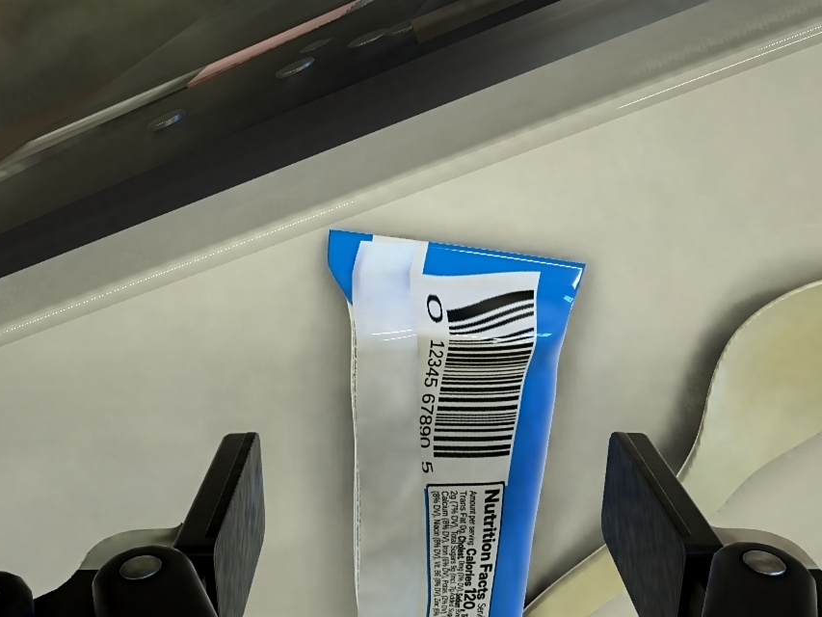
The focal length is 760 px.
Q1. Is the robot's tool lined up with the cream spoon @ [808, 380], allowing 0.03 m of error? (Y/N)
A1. N.

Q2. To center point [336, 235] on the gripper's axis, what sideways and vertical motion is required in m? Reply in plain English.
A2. Move 0.018 m left and 0.042 m up to align with point [336, 235].

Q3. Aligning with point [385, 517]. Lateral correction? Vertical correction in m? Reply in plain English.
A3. Shift it 0.009 m left and 0.015 m down.

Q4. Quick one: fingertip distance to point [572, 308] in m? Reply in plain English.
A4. approx 0.044 m

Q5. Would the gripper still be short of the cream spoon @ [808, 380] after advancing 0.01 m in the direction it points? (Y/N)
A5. Y.

